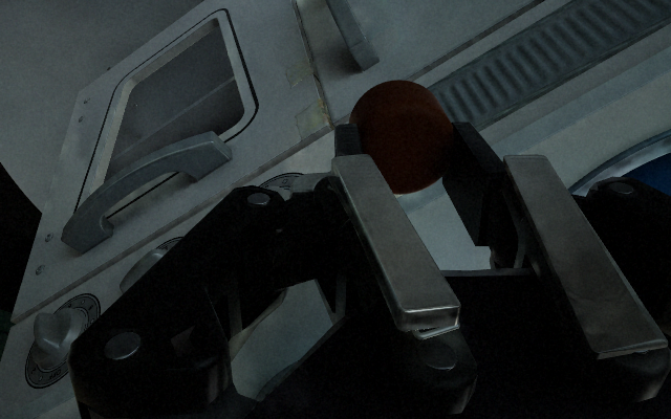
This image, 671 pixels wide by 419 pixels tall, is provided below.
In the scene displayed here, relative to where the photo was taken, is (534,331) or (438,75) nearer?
(534,331)

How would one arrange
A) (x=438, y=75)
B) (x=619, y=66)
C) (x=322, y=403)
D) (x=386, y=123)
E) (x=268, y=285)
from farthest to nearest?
(x=438, y=75) → (x=619, y=66) → (x=386, y=123) → (x=268, y=285) → (x=322, y=403)

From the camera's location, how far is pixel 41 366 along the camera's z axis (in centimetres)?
31.7

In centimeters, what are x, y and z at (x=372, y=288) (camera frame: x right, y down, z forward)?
(0.6, 1.3, 8.9)

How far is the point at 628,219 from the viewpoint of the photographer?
0.12 m

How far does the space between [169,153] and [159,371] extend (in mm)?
268

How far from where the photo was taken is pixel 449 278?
0.10m

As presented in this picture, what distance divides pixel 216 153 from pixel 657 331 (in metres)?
0.29

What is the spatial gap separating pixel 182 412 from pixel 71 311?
0.912 feet

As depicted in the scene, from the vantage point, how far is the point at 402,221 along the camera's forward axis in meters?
0.10

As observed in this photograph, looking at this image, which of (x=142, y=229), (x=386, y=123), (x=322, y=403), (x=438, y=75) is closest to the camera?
(x=322, y=403)

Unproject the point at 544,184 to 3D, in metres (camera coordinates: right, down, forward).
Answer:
(0.042, -0.005, 0.111)

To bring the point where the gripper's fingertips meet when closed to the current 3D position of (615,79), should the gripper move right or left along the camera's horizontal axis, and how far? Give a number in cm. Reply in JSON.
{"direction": "right", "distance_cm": 8.9}

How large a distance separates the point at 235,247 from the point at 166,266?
0.01 meters

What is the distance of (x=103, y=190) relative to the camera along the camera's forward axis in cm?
34.2

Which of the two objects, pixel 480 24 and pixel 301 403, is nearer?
pixel 301 403

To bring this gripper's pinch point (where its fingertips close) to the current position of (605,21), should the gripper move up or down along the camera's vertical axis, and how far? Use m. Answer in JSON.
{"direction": "up", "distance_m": 0.062}

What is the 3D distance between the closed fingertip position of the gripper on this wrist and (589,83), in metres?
0.11

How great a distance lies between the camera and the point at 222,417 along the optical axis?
0.272 feet

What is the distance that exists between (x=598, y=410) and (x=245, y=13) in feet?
1.47

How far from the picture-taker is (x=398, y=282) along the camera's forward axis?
0.08 m

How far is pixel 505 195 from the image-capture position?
12.7 centimetres

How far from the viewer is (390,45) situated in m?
0.32

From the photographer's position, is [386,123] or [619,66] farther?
[619,66]

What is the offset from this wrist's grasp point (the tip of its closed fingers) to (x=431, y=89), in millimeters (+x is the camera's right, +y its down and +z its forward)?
(28, -40, 107)

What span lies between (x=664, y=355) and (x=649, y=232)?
1.93 inches

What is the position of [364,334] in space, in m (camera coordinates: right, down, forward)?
(0.005, 0.020, 0.089)
